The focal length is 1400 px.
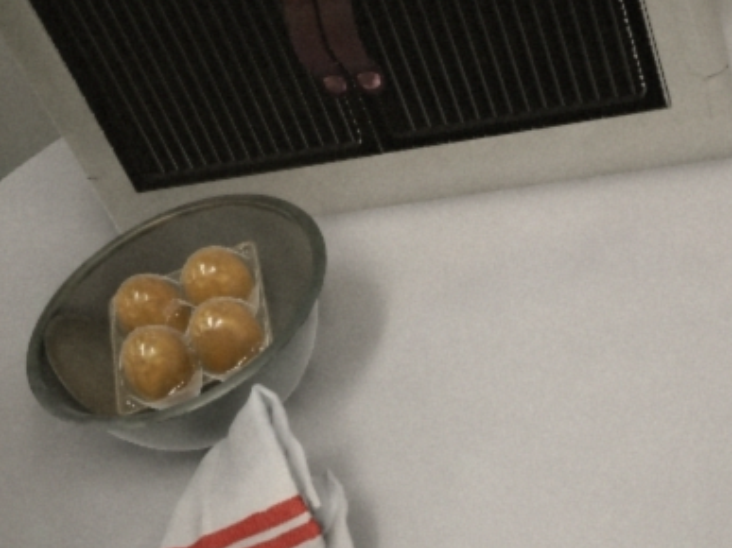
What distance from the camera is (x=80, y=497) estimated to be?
88.4 centimetres

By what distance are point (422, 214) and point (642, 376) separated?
237 millimetres

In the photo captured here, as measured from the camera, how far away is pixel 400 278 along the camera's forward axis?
0.929 metres

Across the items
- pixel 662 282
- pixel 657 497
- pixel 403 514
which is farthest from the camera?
pixel 662 282

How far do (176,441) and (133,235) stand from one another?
6.67 inches

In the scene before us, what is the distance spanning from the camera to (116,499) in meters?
0.871

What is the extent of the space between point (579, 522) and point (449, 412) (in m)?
0.121

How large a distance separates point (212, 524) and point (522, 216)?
0.997 feet

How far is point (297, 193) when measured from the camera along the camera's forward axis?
39.36 inches

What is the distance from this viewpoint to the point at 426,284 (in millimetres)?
916

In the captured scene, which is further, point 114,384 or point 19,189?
point 19,189

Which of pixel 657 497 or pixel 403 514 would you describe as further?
pixel 403 514

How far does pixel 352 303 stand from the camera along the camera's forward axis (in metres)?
0.928

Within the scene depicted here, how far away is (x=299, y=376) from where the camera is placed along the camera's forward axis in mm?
859

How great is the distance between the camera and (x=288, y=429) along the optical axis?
2.488 feet

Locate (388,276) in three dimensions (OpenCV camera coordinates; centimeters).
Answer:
(1.5, 0.2, 93.5)

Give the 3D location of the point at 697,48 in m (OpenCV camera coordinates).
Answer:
(0.202, -0.138, 0.848)
